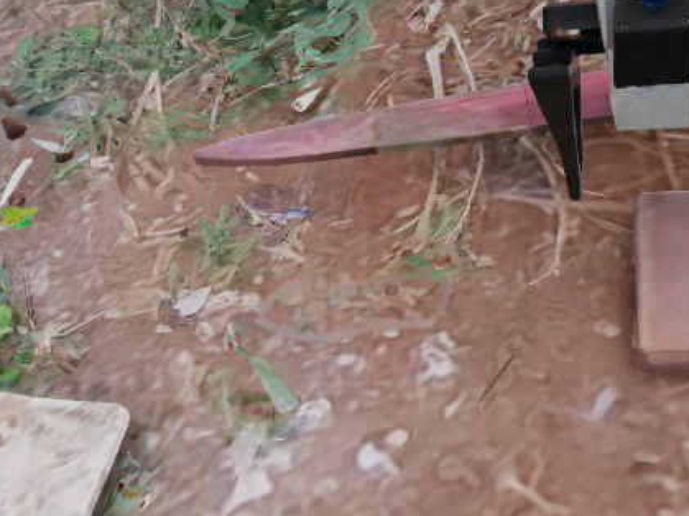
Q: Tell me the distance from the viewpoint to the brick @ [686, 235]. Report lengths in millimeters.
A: about 468 mm
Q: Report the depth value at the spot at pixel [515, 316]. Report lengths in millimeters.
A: about 491 mm
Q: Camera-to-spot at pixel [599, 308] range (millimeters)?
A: about 481 mm
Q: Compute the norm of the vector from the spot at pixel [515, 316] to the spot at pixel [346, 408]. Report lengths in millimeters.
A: about 110 mm
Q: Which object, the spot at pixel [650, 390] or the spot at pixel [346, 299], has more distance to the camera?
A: the spot at pixel [346, 299]
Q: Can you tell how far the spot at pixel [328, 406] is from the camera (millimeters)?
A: about 471 mm
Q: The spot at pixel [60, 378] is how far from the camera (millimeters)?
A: about 544 mm
